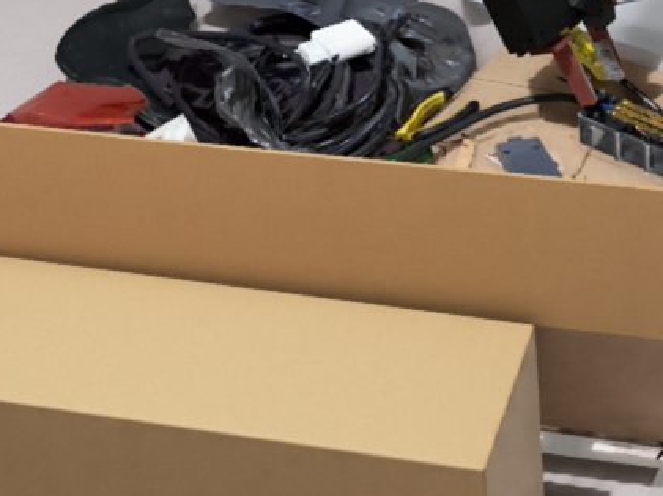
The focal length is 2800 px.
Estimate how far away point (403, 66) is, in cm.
278.5
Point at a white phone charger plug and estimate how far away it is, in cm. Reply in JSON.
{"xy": [353, 40], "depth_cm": 280.5}
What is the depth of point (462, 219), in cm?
219.4
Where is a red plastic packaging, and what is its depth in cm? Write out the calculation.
Pixel: (90, 111)
Opposite edges: (25, 102), (142, 109)
Size in pixels = √((142 - 25)² + (109 - 102)²) = 117 px
Actual size ≈ 11.8 cm
Distance = focal length · actual size / size in pixels = 2800 · 11.8 / 117 = 282.4 cm
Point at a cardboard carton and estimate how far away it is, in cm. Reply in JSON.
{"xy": [260, 493], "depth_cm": 218.8}
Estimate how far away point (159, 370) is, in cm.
221.6
